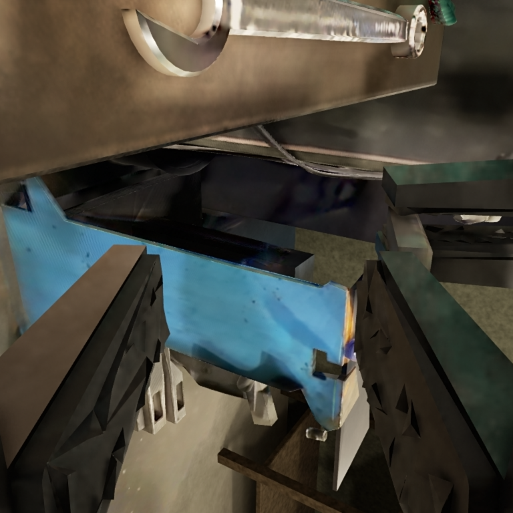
The horizontal offset in the image from the tool tip to the silver spanner is 2.7 centimeters left.
The range from the camera to the silver spanner is 13.0 centimeters.
Pointing the TCP at the turquoise rag at (439, 13) means moving it in the image up.
The off-center distance of the turquoise rag at (439, 13) from the gripper centerline is 11.3 centimeters right.
To line up on the silver spanner, the camera view shows the gripper should go up.
The axial distance from the jaws to the turquoise rag at (439, 13) is 31.4 centimeters.
With the gripper as reference, pixel (405, 47) sits to the right.
Pixel (407, 176) is positioned to the gripper's right.
